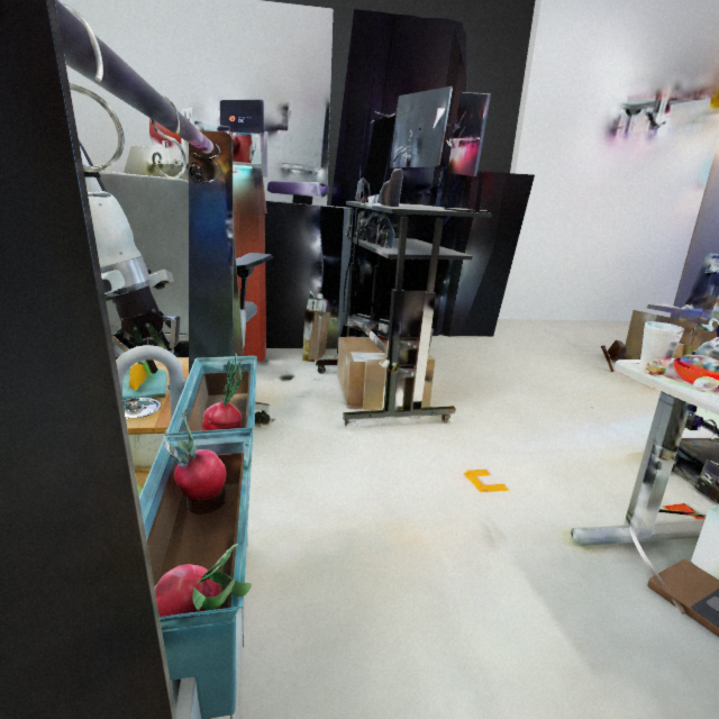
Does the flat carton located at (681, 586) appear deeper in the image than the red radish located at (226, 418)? Yes
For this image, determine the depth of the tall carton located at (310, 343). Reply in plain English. I'd estimate 2.97 m.
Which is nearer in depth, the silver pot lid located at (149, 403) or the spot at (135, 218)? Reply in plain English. Going with the silver pot lid located at (149, 403).
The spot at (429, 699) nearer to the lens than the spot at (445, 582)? Yes
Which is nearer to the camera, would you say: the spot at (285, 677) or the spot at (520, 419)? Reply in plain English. The nearer one is the spot at (285, 677).
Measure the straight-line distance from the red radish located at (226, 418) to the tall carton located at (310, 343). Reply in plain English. Straight line: 2.36 m.
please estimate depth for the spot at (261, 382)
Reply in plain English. Maybe 2.65 m.
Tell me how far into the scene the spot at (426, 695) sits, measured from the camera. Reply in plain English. I'd estimate 1.04 m.
